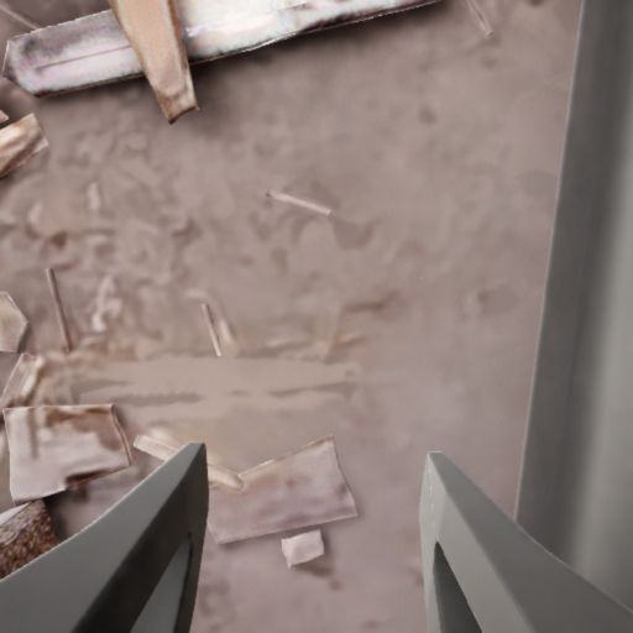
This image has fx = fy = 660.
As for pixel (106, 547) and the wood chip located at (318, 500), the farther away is the wood chip located at (318, 500).
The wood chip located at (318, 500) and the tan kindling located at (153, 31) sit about 18.9 centimeters from each other.
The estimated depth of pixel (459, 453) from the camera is 26.9 centimeters.
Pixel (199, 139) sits 26.0 centimeters from the camera.
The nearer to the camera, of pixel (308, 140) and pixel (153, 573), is pixel (153, 573).
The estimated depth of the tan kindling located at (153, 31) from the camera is 24.2 centimeters.
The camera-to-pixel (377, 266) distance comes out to 26.3 centimeters.
